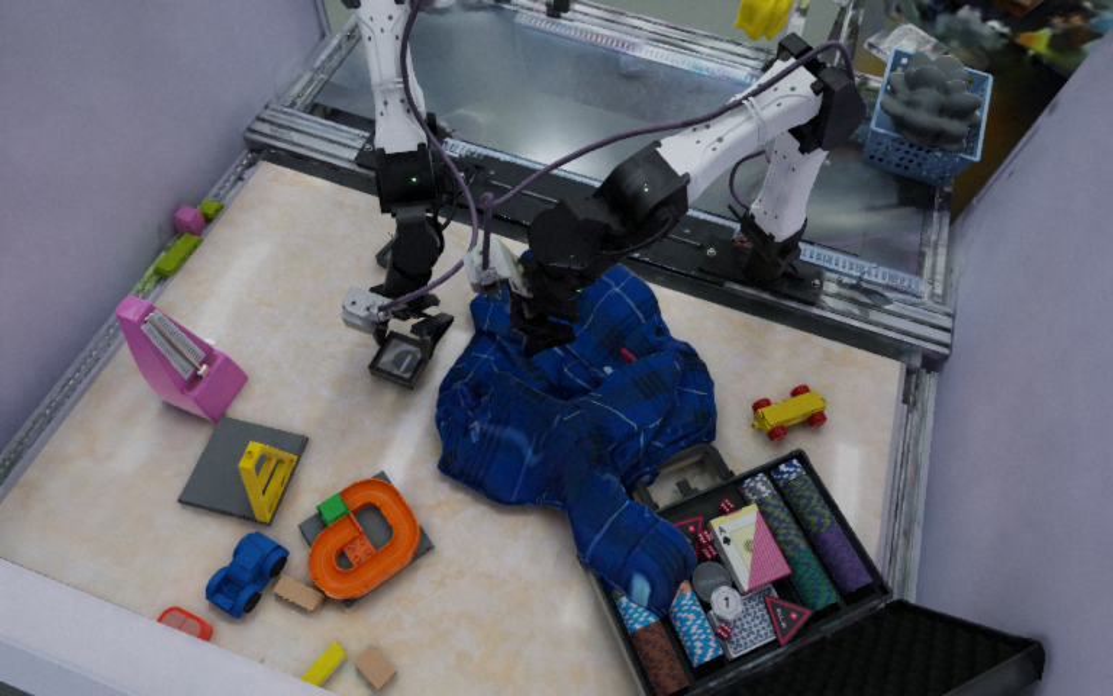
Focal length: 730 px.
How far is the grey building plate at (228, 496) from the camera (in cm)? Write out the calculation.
Real span ≈ 12.6 cm
Edge pixels: (223, 514), (262, 426)
Span in the image = √((262 - 223)² + (514 - 426)²) = 96 px
Distance = focal length · real span / span in the image = 730 · 12.6 / 96 = 95.8 cm
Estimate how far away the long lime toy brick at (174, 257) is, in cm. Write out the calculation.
Real span ≈ 8.2 cm
Edge pixels: (159, 275), (194, 236)
Span in the image = √((194 - 159)² + (275 - 236)²) = 52 px
Distance = focal length · real span / span in the image = 730 · 8.2 / 52 = 115.1 cm
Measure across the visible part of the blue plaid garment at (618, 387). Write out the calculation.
Real span ≈ 33.4 cm
Edge pixels: (533, 505), (666, 323)
Span in the image = √((666 - 533)² + (505 - 323)²) = 225 px
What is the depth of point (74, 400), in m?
1.03
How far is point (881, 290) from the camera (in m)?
1.20
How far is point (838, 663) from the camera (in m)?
0.80
